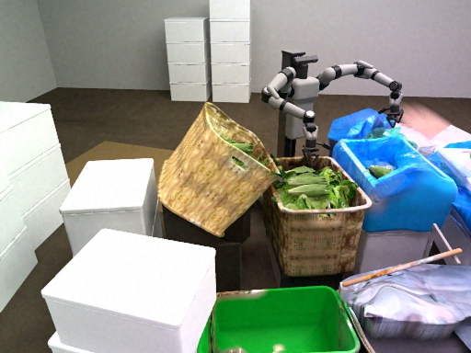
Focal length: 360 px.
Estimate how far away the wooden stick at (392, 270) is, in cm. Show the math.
Real span ≈ 55.3 cm
Edges: (342, 285), (461, 250)
Apparent span = √((461 - 342)² + (285 - 250)²) = 124 px
Distance from the camera = focal length × real span / apparent span = 360 × 55.3 / 124 = 160.5 cm
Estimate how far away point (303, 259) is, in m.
1.924
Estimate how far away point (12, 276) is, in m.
2.106
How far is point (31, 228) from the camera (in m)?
2.426
